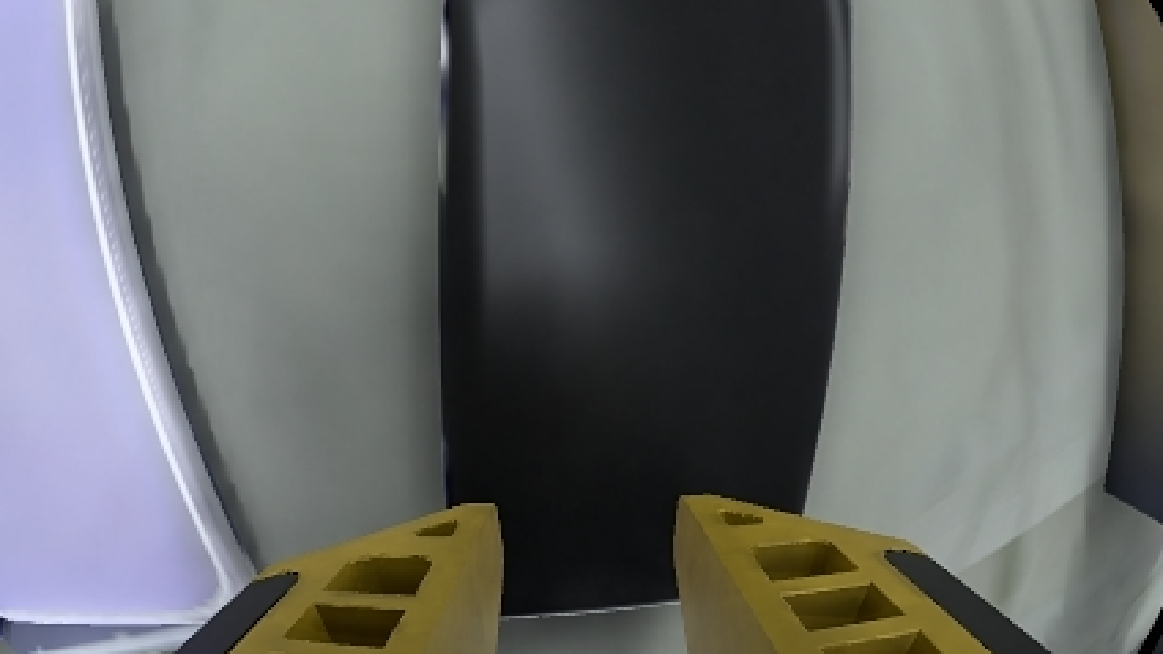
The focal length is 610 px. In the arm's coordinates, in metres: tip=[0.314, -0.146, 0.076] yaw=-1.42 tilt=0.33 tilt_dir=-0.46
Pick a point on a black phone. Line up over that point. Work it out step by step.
Black phone: pixel (715, 61)
Spot straight below the gripper: (554, 455)
Error right in the picture: about 0.037 m
Error up in the picture: about 0.080 m
Picture right, in the arm's axes = (cos(yaw), sin(yaw)) = (cos(-1.42), sin(-1.42)) = (0.150, -0.989)
Picture up, in the arm's axes = (-sin(yaw), cos(yaw)) = (0.989, 0.150)
Move = error right * picture right + error up * picture up = 0.037 * (0.150, -0.989) + 0.080 * (0.989, 0.150) = (0.085, -0.025) m
New position = tip + move = (0.314, -0.146) + (0.085, -0.025) = (0.399, -0.171) m
Length of the move = sqrt(0.085^2 + (-0.025)^2) = 0.089 m
Lined up before the move (within 0.02 m)? 0.089 >= 0.02, so no
